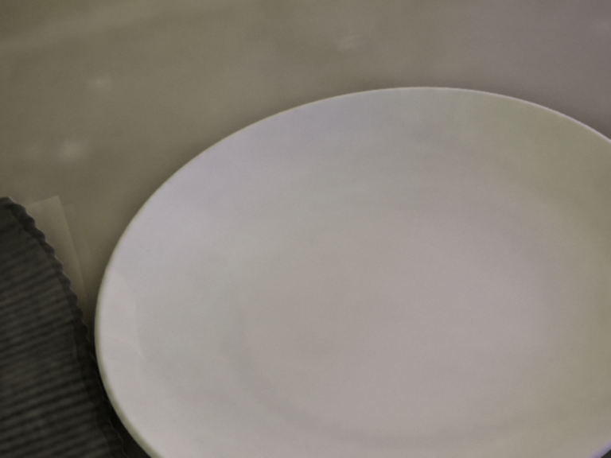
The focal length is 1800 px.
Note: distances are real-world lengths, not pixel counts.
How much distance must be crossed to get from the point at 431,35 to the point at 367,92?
0.151 ft

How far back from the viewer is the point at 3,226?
465mm

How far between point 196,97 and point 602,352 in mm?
151

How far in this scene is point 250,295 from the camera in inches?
17.31

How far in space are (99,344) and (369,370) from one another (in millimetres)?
63

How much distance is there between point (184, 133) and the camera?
0.49 meters

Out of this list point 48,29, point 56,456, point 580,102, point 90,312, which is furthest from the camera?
point 48,29

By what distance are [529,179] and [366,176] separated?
0.04 meters

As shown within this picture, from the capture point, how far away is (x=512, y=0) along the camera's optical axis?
1.686 ft

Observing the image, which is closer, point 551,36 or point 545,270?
point 545,270

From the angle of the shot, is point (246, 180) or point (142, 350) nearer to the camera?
point (142, 350)

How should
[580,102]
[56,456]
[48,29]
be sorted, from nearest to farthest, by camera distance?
[56,456] → [580,102] → [48,29]

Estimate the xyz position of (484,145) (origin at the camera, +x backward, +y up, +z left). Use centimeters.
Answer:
(-45.9, 2.1, -4.6)

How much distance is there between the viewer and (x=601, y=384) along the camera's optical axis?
15.73 inches

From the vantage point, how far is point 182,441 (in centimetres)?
40.2

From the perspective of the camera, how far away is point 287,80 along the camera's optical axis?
50.2cm

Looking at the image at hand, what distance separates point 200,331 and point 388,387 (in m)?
0.05

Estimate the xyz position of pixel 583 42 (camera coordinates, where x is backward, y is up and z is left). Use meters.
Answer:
(-0.497, 0.051, -0.077)

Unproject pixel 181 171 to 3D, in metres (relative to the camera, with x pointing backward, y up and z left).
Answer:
(-0.459, 0.015, 0.032)

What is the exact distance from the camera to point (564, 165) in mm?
448

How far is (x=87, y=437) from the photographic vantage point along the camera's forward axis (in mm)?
414

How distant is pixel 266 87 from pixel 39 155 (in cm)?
6.5

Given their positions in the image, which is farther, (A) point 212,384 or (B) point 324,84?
(B) point 324,84
